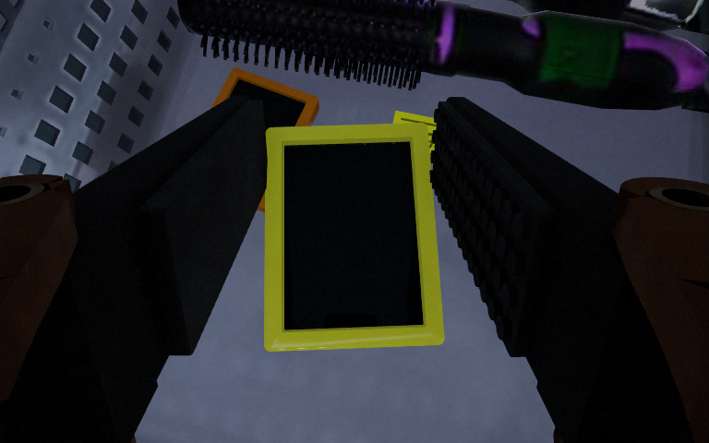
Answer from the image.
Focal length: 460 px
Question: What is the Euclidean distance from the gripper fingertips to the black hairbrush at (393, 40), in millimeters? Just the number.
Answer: 90

